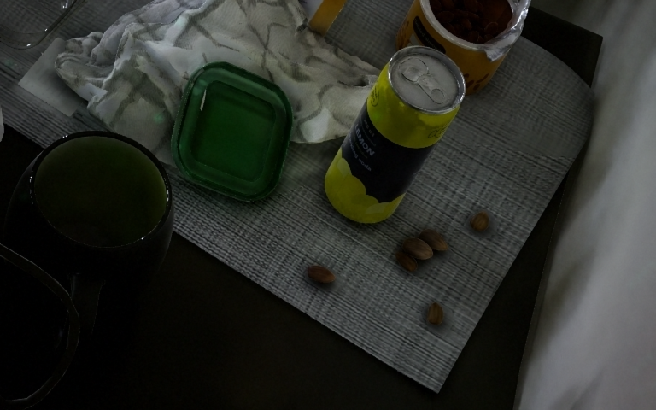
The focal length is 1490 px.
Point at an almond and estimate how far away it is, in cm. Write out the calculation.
Pixel: (324, 272)
Edge pixels: (306, 270), (335, 277)
Size in pixels = √((335 - 306)² + (277 - 270)²) = 30 px
True size ≈ 2.1 cm
Depth = focal length · true size / size in pixels = 1490 · 2.1 / 30 = 104.3 cm
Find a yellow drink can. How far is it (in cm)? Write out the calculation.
Pixel: (395, 151)
Edge pixels: (358, 115), (430, 154)
Size in pixels = √((430 - 358)² + (154 - 115)²) = 82 px
True size ≈ 5.6 cm
Depth = focal length · true size / size in pixels = 1490 · 5.6 / 82 = 101.8 cm
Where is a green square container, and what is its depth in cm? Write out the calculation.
Pixel: (257, 131)
Edge pixels: (215, 191), (249, 71)
Size in pixels = √((249 - 215)² + (191 - 71)²) = 125 px
True size ≈ 9.0 cm
Depth = focal length · true size / size in pixels = 1490 · 9.0 / 125 = 107.3 cm
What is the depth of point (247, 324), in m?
1.013
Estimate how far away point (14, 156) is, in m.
1.028
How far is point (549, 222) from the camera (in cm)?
113.8
